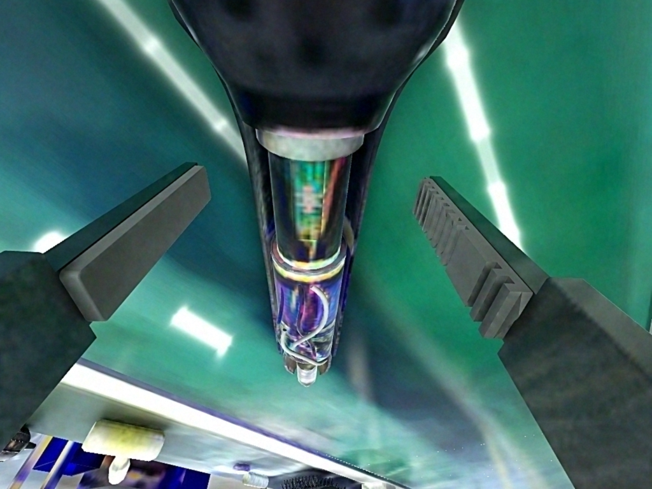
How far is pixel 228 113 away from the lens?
11.5 cm

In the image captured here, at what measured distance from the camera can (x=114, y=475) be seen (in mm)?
408

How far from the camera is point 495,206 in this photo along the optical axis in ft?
0.479

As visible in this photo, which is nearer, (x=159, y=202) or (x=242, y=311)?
(x=159, y=202)

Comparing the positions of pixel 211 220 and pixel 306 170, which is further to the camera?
pixel 211 220

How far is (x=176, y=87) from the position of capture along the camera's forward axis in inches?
4.27

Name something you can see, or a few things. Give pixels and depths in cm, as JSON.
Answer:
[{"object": "mallet", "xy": [140, 441], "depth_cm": 33.0}]

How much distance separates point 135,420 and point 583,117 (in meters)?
0.488

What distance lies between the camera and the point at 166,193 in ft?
0.225

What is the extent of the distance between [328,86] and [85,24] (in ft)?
0.327

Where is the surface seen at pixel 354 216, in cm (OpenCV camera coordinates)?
(1.3, -1.2, 11.9)

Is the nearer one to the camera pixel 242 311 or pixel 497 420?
pixel 242 311

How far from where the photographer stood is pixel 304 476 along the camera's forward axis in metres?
0.538

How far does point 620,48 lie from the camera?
102 millimetres

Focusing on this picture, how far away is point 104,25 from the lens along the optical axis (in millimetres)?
96

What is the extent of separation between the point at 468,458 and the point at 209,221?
1.923 feet

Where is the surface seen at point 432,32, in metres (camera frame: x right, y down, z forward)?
(0.024, -0.048, 0.062)

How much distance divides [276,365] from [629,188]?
0.887ft
